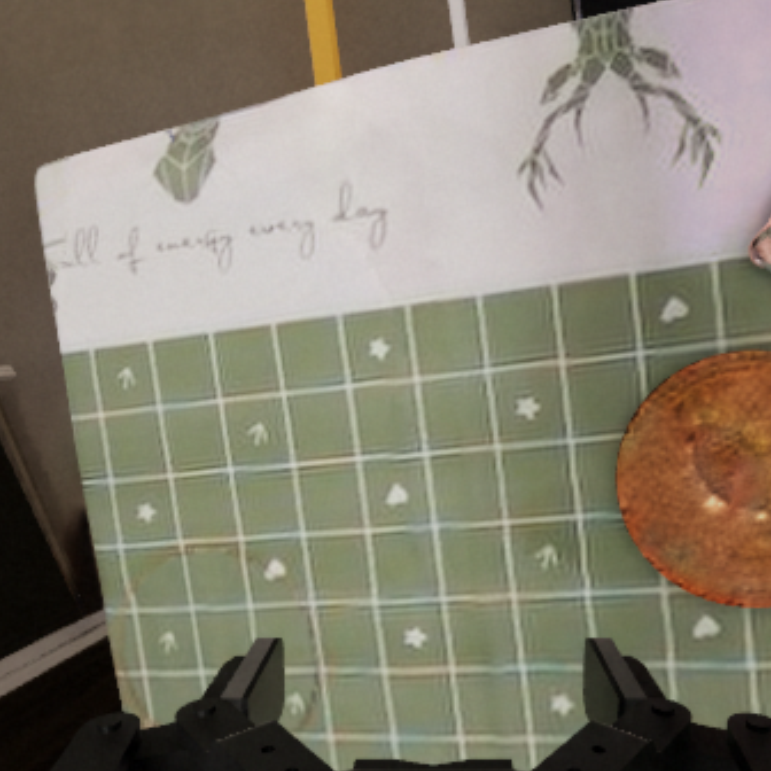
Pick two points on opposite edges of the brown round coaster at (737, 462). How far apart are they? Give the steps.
Physical size: about 15.6 cm
Opposite edges: (756, 348), (756, 608)
Size in the image = 608 - 348 = 260 px
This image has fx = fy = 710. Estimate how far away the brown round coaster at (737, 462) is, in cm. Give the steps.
Depth = focal length * physical size / size in the image = 710 * 15.6 / 260 = 42.6 cm
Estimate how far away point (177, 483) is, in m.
0.521
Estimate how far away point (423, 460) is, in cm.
47.5
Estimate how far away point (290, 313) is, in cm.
48.7
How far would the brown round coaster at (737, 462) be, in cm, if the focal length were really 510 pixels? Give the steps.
Depth = focal length * physical size / size in the image = 510 * 15.6 / 260 = 30.6 cm
